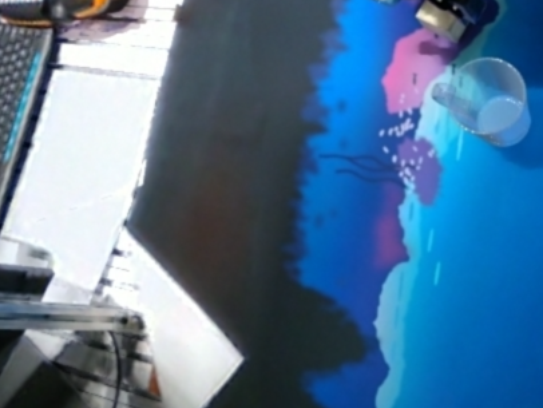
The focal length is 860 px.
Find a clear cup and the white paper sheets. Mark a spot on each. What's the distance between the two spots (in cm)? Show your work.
Clear cup: at (482, 88), depth ≈ 106.4 cm
White paper sheets: at (88, 213), depth ≈ 131.2 cm
Difference across the image ≈ 57.3 cm
Depth difference = 131.2 - 106.4 = 24.8 cm
Total distance = √(difference across the image² + depth difference²) = √(57.3² + 24.8²) = 62.4 cm
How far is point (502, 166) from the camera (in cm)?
108.4
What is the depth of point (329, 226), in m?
1.155
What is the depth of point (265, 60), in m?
1.254
